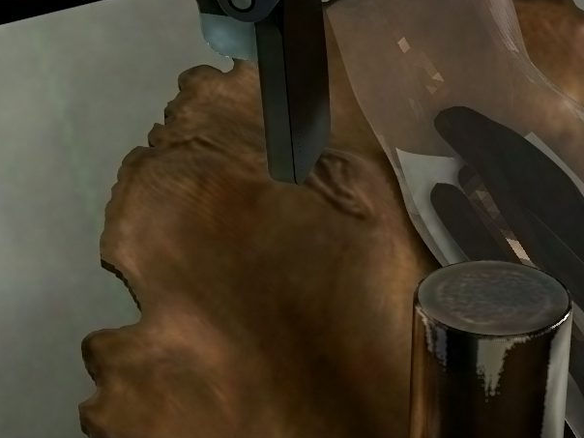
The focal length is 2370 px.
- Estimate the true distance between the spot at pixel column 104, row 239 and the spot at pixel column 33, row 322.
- About 62 millimeters.
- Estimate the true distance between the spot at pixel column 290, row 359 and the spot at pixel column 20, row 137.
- About 171 millimeters.
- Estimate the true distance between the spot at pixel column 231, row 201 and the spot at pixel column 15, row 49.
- About 186 millimeters.
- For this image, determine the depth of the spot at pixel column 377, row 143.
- About 657 millimeters.
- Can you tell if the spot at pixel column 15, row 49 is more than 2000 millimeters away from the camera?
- No.
